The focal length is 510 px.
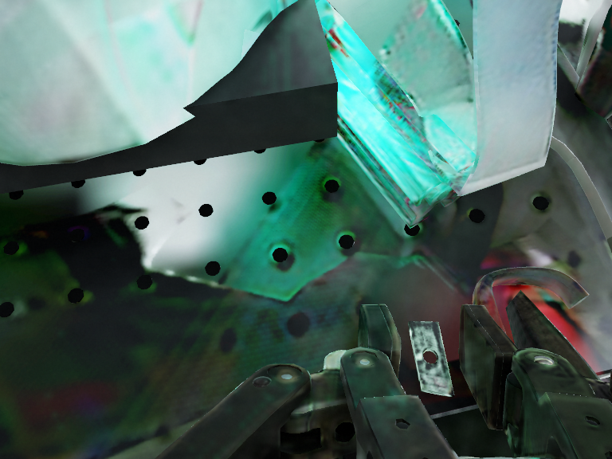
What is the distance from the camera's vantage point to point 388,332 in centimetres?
13.8

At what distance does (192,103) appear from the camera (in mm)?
161

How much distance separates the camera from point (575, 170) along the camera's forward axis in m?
0.196

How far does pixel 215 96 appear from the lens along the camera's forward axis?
16.2 cm

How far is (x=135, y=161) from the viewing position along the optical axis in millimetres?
179

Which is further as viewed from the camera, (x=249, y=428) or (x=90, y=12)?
(x=90, y=12)

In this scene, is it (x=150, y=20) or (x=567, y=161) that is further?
(x=567, y=161)

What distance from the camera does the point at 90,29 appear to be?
133 millimetres

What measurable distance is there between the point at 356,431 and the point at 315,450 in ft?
0.063

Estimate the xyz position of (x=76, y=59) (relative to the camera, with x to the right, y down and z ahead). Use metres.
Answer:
(-0.061, -0.046, 0.136)

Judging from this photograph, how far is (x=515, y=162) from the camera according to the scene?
0.167 m

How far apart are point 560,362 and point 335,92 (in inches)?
4.05

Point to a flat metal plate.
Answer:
(431,378)

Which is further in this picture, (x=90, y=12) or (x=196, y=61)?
(x=196, y=61)

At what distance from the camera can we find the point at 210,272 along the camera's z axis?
187 millimetres

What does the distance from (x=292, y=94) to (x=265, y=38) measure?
26 mm

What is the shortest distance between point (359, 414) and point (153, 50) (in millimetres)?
113

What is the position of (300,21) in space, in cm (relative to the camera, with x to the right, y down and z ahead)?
(-0.2, -7.2, 17.7)
